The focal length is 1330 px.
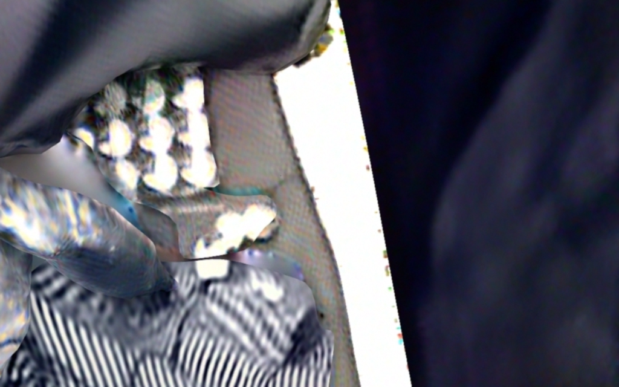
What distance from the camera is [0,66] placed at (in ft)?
2.54

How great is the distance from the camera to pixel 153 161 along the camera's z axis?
2.749 feet

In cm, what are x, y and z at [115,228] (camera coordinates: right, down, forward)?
(-11.3, 2.1, 77.3)

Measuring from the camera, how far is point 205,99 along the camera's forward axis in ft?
2.81

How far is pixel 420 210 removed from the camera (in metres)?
0.91

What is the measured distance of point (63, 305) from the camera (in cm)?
79.0

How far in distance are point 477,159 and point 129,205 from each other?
0.24 metres

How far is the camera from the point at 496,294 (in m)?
0.89

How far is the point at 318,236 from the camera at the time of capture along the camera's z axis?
0.84 metres

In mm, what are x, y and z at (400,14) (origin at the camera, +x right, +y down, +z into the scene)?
(65, -127, 944)

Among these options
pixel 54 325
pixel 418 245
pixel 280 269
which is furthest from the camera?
pixel 418 245

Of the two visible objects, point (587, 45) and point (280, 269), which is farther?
point (587, 45)

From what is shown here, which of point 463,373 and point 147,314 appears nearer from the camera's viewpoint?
point 147,314

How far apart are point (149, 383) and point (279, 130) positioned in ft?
0.61

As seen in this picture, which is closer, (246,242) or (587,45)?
(246,242)

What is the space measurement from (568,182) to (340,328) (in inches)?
7.99

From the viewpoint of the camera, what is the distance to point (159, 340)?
791mm

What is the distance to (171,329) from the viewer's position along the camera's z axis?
0.80 meters

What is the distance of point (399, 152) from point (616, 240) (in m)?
0.16

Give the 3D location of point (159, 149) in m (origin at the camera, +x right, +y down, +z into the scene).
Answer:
(-0.095, -0.028, 0.840)

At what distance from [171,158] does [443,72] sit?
0.701 ft

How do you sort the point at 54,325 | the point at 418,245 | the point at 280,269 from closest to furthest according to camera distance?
the point at 54,325
the point at 280,269
the point at 418,245

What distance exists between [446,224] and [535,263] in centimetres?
6.6
